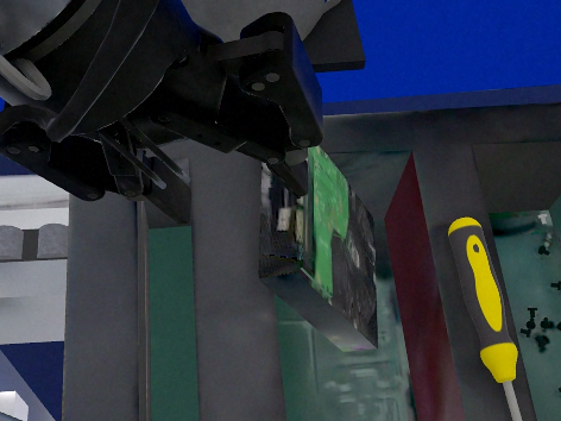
* **deeper of the point at (216, 29) and the silver-grey hard drive at (307, 239):** the point at (216, 29)
* **the point at (313, 218) z distance from camera:** 0.476 m
* **more distant: the point at (157, 132) or the point at (505, 394):** the point at (505, 394)
* **closer: the point at (333, 144) or the point at (92, 173):** the point at (92, 173)
* **the point at (332, 339) z-depth:** 0.544 m
* **straight-line distance the silver-grey hard drive at (307, 239) to the point at (92, 173):** 0.130 m
* **line length the point at (216, 29) to the point at (332, 339):** 0.269 m
